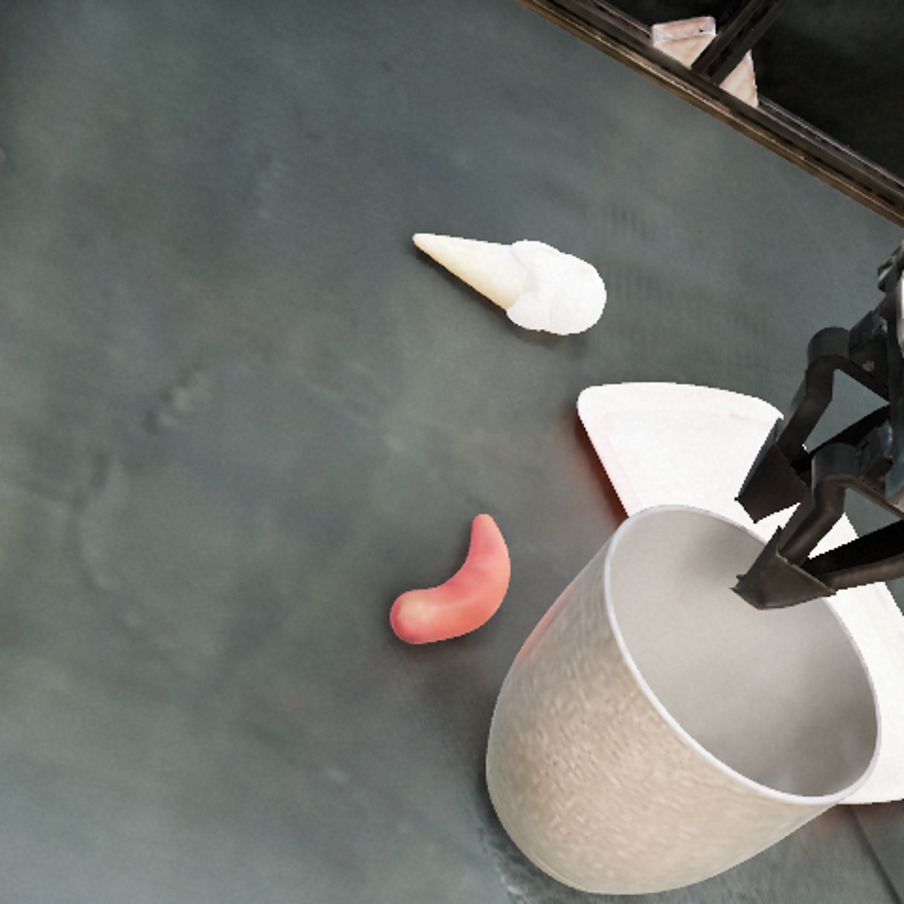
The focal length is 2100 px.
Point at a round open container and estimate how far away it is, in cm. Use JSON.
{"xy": [654, 795], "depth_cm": 71.0}
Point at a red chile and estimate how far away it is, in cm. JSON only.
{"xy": [484, 560], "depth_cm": 84.1}
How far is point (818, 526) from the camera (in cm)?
73.1
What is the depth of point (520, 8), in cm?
118.5
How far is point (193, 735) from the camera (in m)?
0.721
